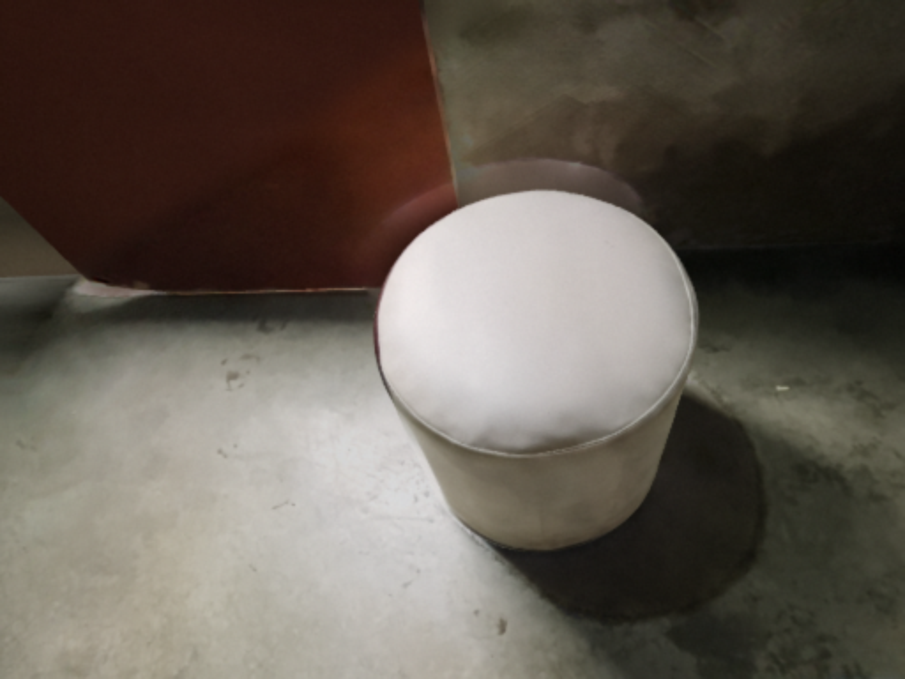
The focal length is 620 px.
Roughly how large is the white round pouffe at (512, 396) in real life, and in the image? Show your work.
True size ~ 54.4 cm
Endpoints: (469, 530), (579, 194)
Size in the image = sqrt((579 - 469)**2 + (530 - 194)**2) = 354 px
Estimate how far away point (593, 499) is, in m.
0.84
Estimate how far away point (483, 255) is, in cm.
85.1
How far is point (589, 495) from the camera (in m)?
0.83
